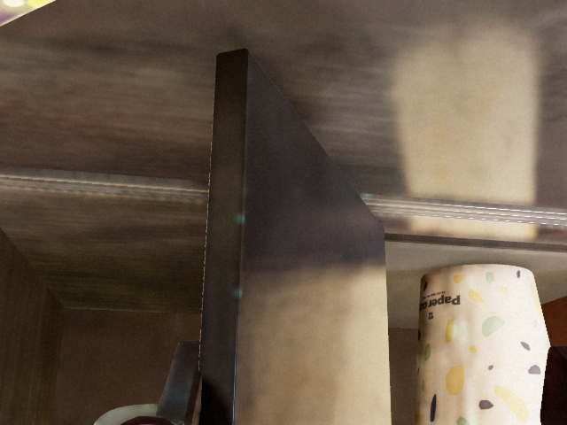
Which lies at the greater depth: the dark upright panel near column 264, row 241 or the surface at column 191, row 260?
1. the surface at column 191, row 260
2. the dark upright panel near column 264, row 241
1.
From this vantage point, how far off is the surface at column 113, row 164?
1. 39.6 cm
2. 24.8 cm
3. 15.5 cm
2.
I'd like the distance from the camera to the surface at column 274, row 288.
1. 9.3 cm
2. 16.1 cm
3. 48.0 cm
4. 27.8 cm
2.
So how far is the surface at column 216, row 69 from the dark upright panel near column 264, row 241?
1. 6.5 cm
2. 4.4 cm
2.
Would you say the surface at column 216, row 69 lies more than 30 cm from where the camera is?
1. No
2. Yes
1.
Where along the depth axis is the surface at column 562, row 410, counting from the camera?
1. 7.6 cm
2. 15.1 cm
2.
